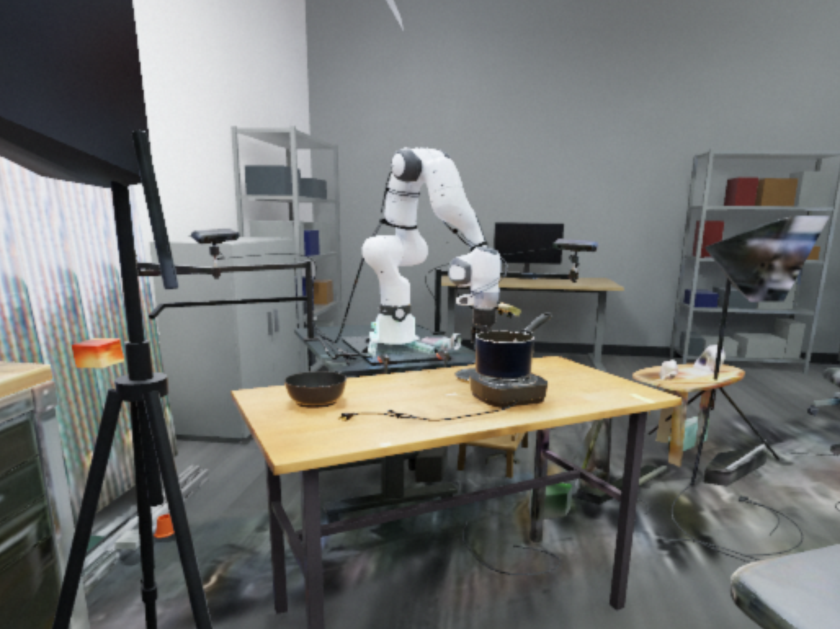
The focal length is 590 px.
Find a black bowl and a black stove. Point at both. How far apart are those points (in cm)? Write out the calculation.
Black bowl: at (322, 394), depth ≈ 158.1 cm
Black stove: at (525, 396), depth ≈ 163.0 cm
Offset across the image ≈ 55.0 cm
Depth offset = 163.0 − 158.1 = 4.9 cm
Total distance = √(offset across the image² + depth offset²) = √(55.0² + 4.9²) = 55.2 cm
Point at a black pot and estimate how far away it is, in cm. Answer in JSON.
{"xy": [502, 353], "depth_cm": 160.2}
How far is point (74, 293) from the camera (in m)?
2.201
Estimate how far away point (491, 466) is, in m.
3.066
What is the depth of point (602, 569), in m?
2.177
